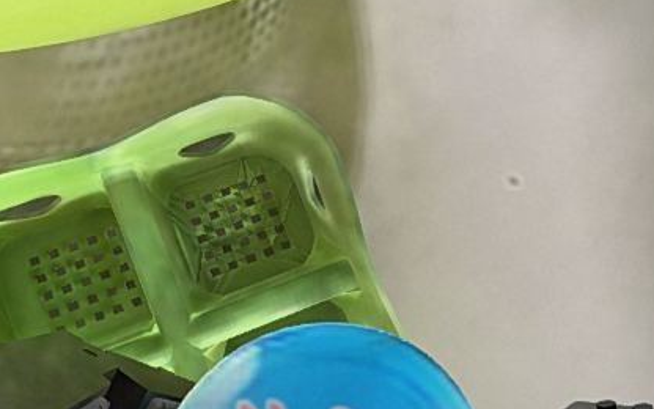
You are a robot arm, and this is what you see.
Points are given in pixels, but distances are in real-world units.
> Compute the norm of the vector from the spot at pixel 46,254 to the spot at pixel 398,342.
~16 cm
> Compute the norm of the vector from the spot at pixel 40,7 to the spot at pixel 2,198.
~12 cm
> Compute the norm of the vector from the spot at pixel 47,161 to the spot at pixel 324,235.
~10 cm
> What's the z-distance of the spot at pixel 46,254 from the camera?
The camera is 24 cm from the spot at pixel 46,254.
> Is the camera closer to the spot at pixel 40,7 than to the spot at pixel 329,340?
yes
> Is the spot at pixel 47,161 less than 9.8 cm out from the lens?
no
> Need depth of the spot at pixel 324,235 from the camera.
24 cm from the camera.
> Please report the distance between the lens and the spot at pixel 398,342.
It's roughly 13 cm from the lens.
